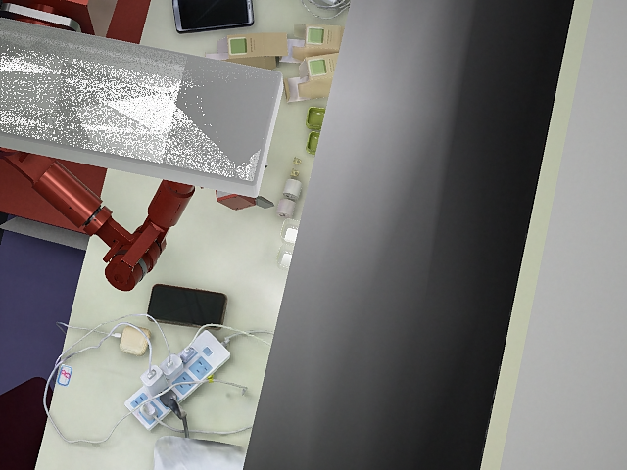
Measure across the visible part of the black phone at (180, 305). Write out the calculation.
Physical size ≈ 14.8 cm
Edges: (148, 301), (226, 312)
Size in pixels = √((226 − 148)² + (312 − 301)²) = 79 px
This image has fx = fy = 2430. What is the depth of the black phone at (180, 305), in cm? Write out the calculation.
Depth = focal length × physical size ÷ size in pixels = 2430 × 14.8 ÷ 79 = 455.2 cm
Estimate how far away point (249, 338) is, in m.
4.586
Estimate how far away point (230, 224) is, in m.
4.655
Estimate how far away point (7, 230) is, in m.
5.309
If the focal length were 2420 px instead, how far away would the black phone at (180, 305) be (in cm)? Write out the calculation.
Depth = focal length × physical size ÷ size in pixels = 2420 × 14.8 ÷ 79 = 453.4 cm
